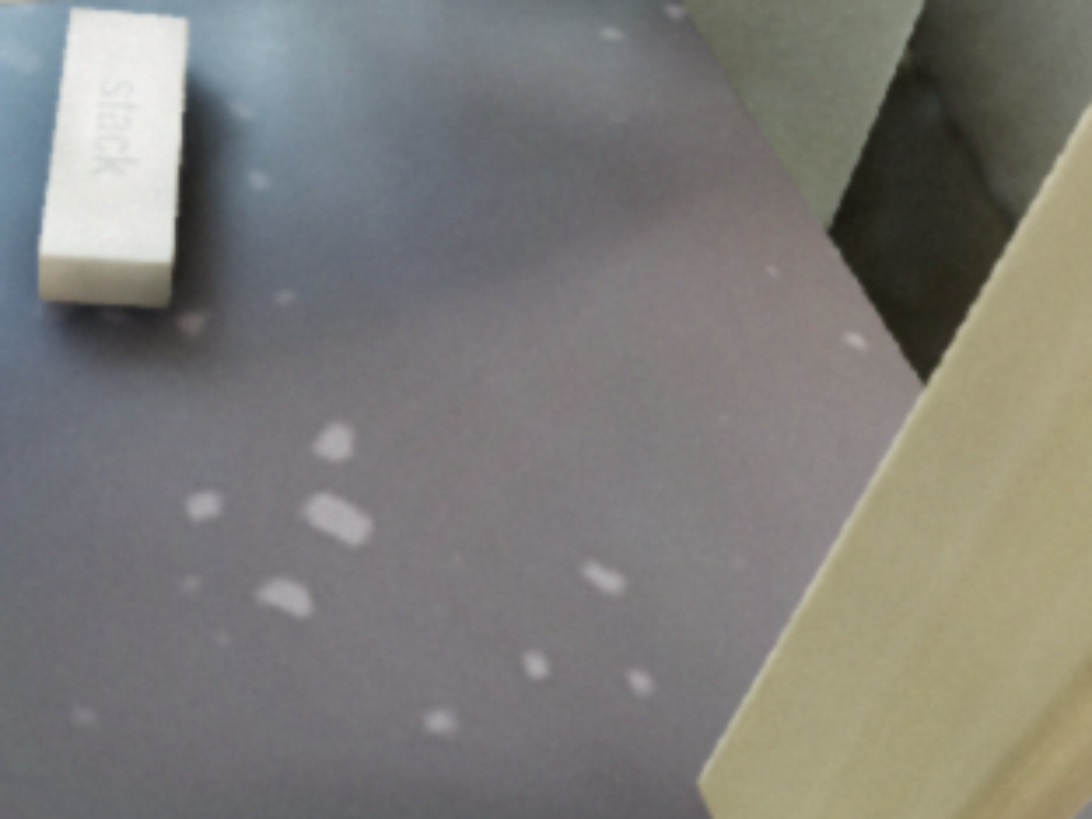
Query: Please report the distance between the lens and the small white carton at (106, 96). (Unit: inches) No need to be exact.
Result: 16 inches
Query: How much jaw opening does the small white carton at (106, 96) require (inches)? No need to be exact.
Result: 1 inch
